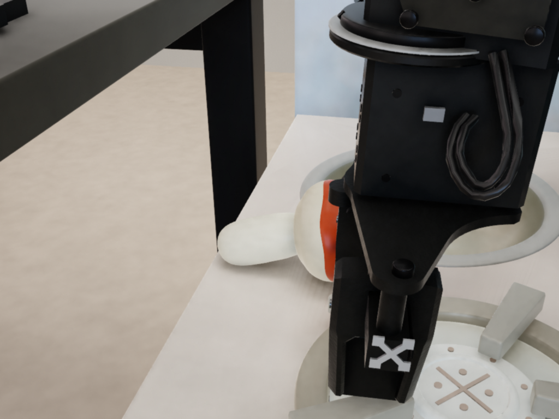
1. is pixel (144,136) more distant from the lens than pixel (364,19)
Yes
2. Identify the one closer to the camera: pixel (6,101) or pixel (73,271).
Pixel (6,101)
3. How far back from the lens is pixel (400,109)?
Around 0.164 metres
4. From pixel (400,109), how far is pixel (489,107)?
Around 0.022 metres
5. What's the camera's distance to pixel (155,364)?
Around 0.275 metres
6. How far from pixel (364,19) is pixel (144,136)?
Around 1.968 metres
